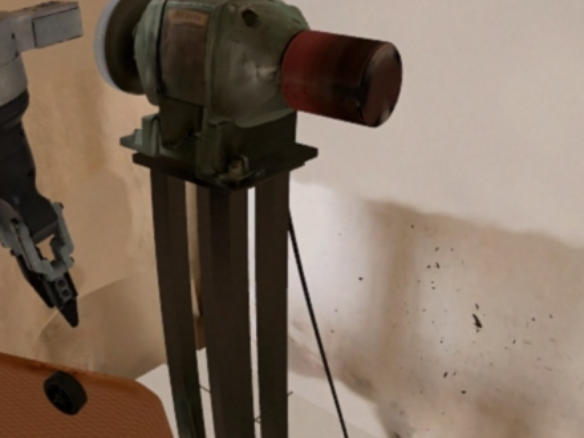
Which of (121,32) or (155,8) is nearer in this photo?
(155,8)

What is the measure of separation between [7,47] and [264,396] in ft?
1.956

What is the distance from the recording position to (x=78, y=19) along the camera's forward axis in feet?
1.319

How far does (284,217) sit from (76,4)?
373 millimetres

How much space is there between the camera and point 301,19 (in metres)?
0.575

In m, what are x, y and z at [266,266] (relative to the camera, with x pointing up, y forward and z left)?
(-0.057, 0.718, 0.032)

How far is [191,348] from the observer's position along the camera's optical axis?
30.51 inches

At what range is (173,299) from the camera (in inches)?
28.59

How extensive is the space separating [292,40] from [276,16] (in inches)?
1.33

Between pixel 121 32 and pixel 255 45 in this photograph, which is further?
pixel 121 32

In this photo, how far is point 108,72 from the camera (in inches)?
25.67

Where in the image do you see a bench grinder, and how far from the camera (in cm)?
(244, 122), 57.5 cm

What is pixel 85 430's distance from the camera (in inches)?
19.33

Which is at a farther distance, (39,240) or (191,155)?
(191,155)

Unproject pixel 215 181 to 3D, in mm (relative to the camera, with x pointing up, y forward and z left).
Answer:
(36, 574, 74)

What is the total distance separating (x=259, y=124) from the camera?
601 mm

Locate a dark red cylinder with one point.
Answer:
[360,84]

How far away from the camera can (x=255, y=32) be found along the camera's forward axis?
0.530 metres

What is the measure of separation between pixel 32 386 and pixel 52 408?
40 mm
